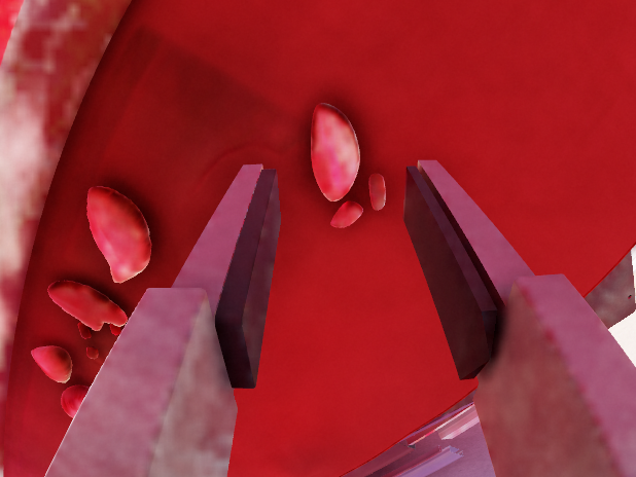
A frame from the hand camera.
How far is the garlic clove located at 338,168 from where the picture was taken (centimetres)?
~10.8 centimetres.
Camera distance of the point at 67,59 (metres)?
~0.081 metres.
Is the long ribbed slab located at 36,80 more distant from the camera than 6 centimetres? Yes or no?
Yes.
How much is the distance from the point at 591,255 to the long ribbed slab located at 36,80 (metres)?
~0.194 metres.
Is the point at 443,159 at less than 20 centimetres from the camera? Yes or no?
Yes.
